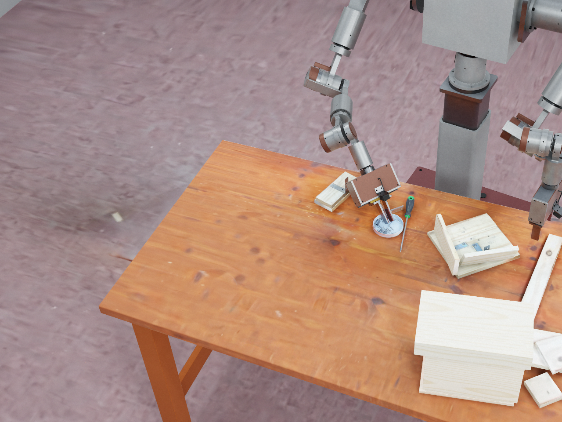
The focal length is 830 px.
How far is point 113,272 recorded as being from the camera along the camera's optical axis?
368.7 centimetres

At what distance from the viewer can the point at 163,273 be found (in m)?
2.54

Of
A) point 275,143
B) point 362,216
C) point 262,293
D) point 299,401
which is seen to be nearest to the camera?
point 262,293

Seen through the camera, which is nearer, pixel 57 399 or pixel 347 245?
pixel 347 245

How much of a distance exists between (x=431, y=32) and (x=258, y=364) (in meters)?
1.18

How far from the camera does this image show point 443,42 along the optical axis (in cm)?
264.1

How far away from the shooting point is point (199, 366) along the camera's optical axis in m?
3.05

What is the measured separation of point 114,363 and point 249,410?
0.60 m

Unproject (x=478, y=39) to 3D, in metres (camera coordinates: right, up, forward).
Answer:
(0.611, 0.529, 2.562)

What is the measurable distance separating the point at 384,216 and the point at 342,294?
0.31 meters

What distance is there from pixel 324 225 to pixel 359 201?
153 mm

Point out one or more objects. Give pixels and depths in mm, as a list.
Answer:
- long pine strip (549,250): 2479 mm
- large wooden box (459,346): 2007 mm
- white screw bowl (397,228): 2601 mm
- small pine board (330,193): 2695 mm

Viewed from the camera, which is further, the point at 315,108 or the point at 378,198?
the point at 315,108

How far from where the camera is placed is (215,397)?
10.446 feet

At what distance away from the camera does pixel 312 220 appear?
2.66m

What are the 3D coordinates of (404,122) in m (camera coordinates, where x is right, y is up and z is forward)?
(0.638, 0.458, 4.295)

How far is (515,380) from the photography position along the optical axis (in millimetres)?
2050

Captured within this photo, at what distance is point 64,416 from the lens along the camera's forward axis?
3170mm
